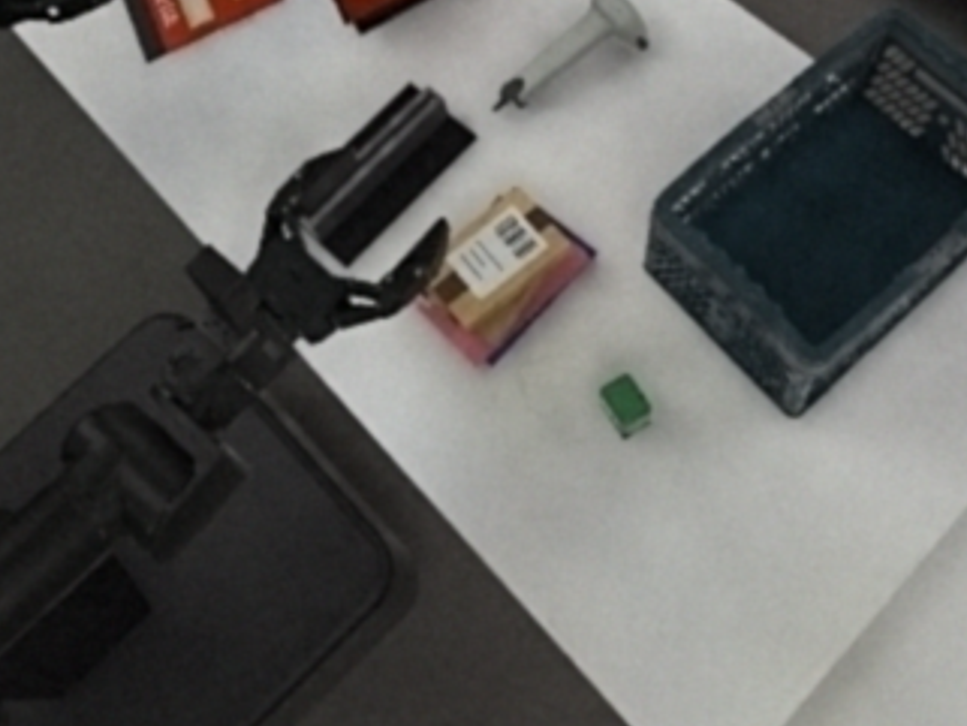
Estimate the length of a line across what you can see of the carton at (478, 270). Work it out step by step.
Physical size ~ 13.6 cm
Endpoints: (441, 300), (546, 217)
Size in pixels = sqrt((546 - 441)**2 + (300 - 217)**2) = 134 px
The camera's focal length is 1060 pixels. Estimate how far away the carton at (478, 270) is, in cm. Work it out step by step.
Distance = focal length * physical size / size in pixels = 1060 * 13.6 / 134 = 107.6 cm
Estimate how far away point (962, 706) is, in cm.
93.2
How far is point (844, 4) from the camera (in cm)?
203.4
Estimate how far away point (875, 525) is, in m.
0.968
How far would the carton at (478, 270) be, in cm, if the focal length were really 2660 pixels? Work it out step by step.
Distance = focal length * physical size / size in pixels = 2660 * 13.6 / 134 = 270.0 cm
